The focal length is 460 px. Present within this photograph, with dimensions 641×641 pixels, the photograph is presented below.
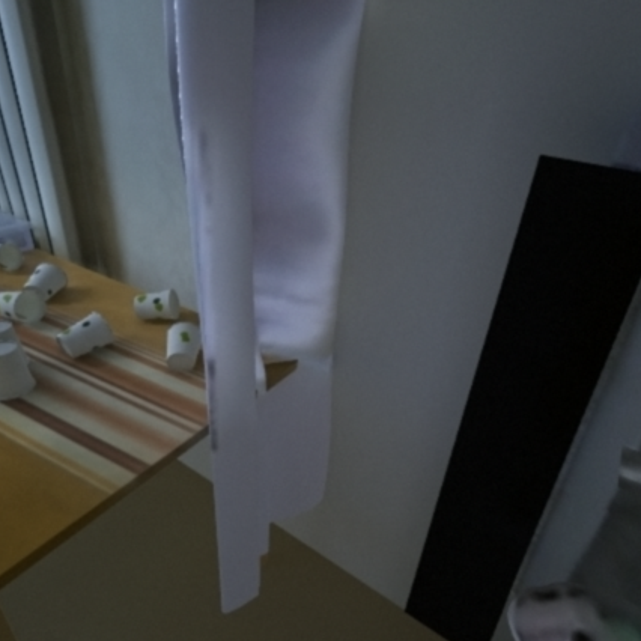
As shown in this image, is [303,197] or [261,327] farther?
[261,327]

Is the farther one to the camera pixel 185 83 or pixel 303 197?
pixel 303 197

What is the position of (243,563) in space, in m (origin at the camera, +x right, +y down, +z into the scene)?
(-0.158, 0.500, 0.944)

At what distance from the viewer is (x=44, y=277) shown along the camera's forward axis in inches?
44.16

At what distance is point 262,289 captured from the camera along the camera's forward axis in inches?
35.80

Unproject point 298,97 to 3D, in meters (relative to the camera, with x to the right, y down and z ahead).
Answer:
(-0.035, -0.368, 0.774)

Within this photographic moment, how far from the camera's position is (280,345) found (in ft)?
3.16

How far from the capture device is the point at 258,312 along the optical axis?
0.92 metres

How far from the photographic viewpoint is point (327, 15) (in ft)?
2.39

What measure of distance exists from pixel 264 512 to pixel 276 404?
25.4 cm

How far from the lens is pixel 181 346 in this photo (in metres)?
0.91

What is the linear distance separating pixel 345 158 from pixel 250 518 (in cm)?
70.8

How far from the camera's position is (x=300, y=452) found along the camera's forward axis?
1.10m

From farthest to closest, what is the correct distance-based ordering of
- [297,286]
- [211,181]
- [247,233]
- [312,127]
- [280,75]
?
[297,286] > [312,127] > [280,75] > [247,233] > [211,181]

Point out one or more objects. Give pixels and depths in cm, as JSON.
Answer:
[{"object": "pale lavender curtain", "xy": [279, 295], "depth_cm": 92.5}, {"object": "white leaf cup", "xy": [9, 303], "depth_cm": 100.9}]

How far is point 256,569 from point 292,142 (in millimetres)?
865

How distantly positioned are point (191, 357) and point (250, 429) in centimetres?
20.4

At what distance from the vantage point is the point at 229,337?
0.69m
